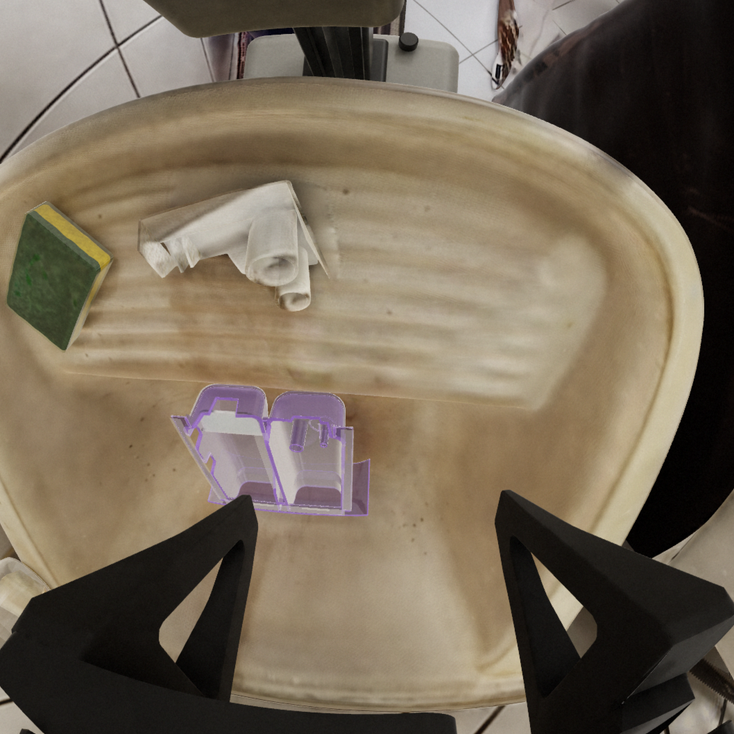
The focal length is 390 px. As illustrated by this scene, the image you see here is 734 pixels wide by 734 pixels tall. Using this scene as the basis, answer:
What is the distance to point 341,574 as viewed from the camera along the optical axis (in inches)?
16.74

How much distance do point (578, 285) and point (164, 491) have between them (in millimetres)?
547

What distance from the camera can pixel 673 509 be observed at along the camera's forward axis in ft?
0.716

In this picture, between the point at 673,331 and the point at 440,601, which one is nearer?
the point at 673,331

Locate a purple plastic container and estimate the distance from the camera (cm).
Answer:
(243, 447), 46.6 cm

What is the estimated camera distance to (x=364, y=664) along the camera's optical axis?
12.74 inches

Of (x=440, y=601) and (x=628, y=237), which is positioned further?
(x=440, y=601)

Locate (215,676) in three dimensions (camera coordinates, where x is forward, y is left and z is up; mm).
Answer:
(70, 39, -79)

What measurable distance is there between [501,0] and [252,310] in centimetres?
115.8

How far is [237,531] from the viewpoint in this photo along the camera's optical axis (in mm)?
96

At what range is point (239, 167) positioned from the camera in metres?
0.189

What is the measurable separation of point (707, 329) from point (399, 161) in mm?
255

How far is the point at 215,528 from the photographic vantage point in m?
0.082

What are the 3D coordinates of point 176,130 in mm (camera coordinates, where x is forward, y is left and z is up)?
(166, 102, 132)

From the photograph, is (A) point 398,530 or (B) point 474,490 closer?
(B) point 474,490

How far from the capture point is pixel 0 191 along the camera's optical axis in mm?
163

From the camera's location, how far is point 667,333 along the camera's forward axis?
18.7 centimetres

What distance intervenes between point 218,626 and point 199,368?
243 mm
